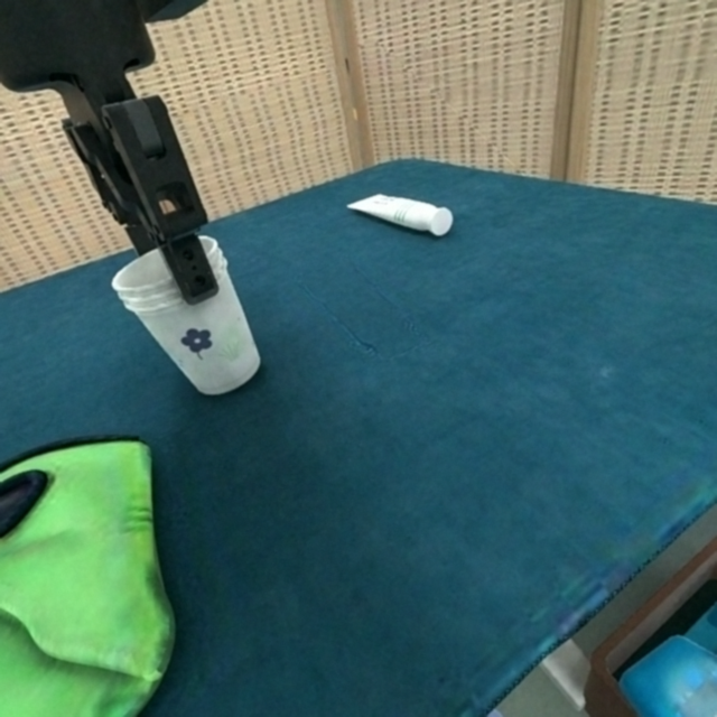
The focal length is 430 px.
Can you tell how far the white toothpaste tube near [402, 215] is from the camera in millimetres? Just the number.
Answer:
503
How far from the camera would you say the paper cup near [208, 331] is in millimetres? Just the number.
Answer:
281
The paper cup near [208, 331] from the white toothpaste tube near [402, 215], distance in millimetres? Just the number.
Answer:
306
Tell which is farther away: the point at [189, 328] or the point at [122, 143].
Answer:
point at [189, 328]
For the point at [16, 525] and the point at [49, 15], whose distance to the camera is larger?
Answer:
point at [16, 525]
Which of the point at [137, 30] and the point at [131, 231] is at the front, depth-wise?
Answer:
point at [137, 30]
